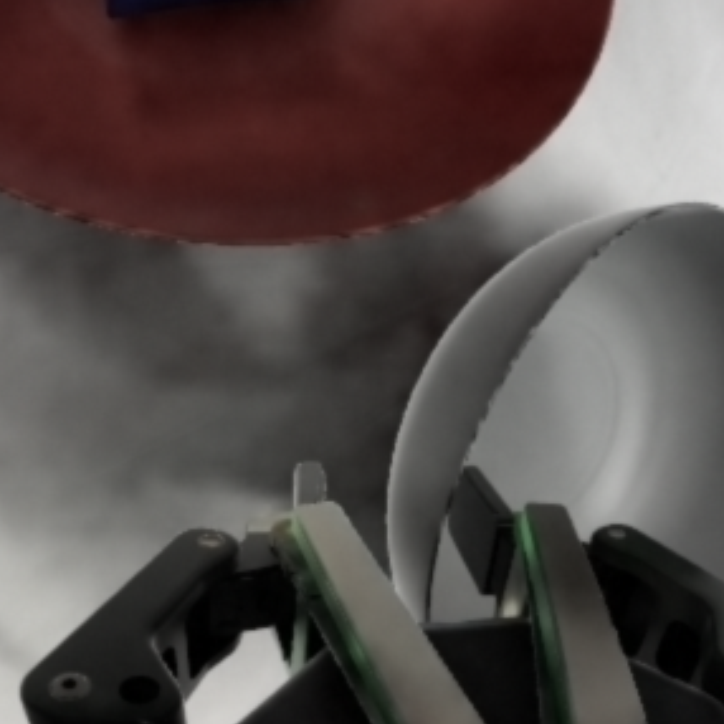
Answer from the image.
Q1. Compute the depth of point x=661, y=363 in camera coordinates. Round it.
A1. 22cm

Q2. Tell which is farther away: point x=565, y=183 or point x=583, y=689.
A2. Point x=565, y=183

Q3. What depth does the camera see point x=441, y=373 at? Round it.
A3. 14cm

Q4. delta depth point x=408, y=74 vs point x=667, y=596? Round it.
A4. 4cm

